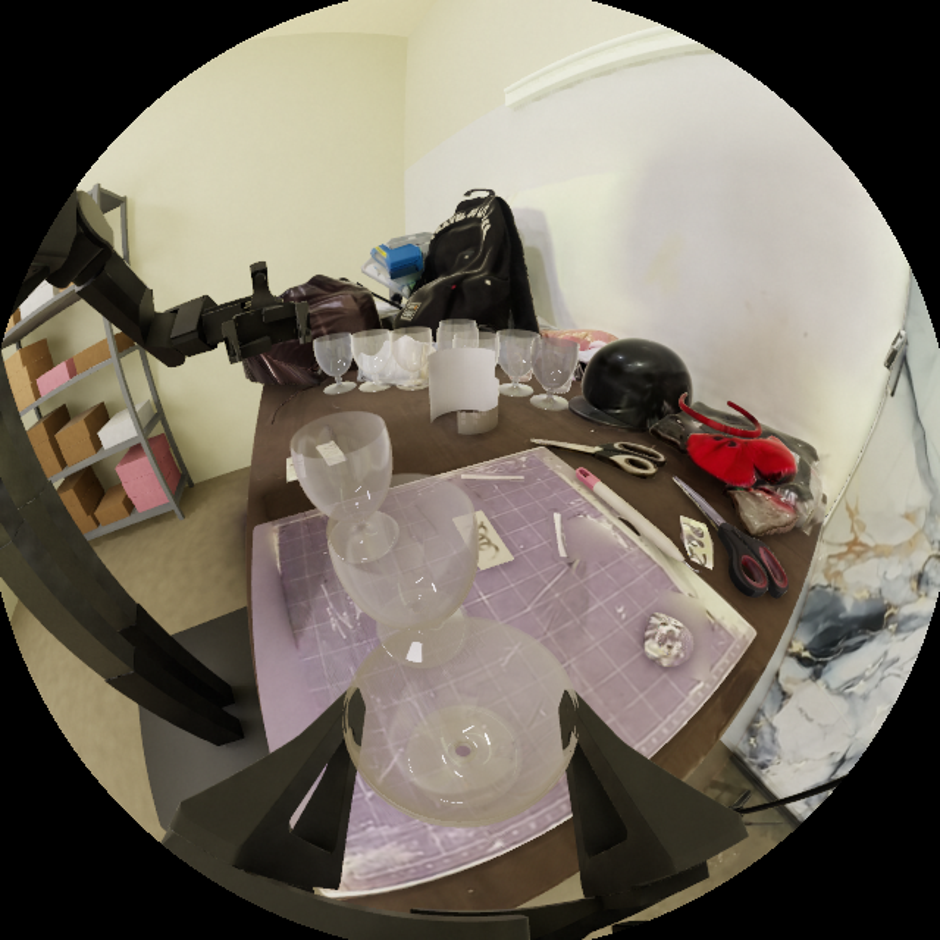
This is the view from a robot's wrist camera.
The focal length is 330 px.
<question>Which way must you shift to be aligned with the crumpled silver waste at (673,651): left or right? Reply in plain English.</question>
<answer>The lateral correction needed for the crumpled silver waste at (673,651) is to the right.</answer>
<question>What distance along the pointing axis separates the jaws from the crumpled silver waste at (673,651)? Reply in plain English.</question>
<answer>The fingertips would draw level with the crumpled silver waste at (673,651) after a forward move of 6.5 cm.</answer>
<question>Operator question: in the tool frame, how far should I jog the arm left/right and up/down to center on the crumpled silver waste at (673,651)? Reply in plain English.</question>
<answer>The in-plane displacement from the gripper axis to the crumpled silver waste at (673,651) amounts to 14.4 cm right and 6.6 cm down.</answer>
